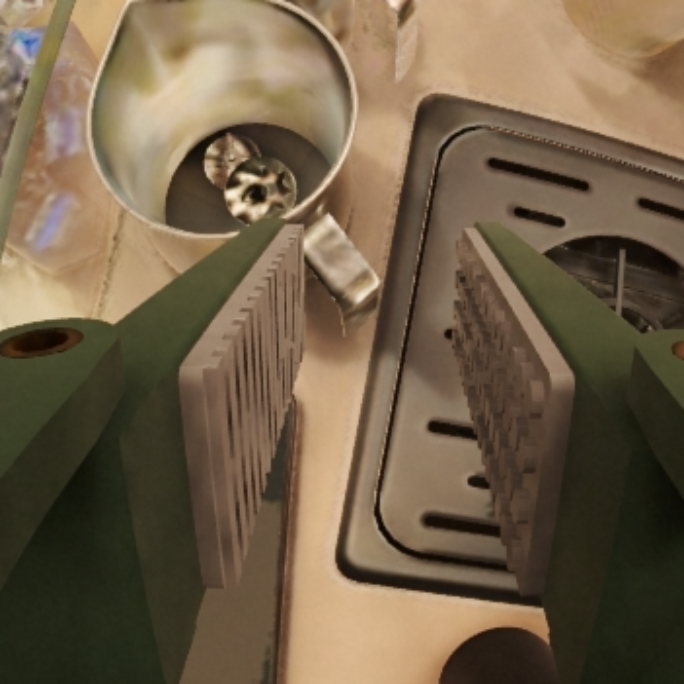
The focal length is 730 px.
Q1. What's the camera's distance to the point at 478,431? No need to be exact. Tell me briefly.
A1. Looks like 9 cm.

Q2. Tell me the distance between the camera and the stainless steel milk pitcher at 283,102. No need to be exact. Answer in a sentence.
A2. That's 26 cm.

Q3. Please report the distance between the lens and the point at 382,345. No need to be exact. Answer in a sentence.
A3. Its depth is about 28 cm.

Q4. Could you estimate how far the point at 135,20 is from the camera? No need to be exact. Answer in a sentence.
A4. That's 19 cm.

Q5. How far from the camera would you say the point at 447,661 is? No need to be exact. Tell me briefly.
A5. Roughly 27 cm.

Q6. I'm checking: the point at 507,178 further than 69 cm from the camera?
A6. no

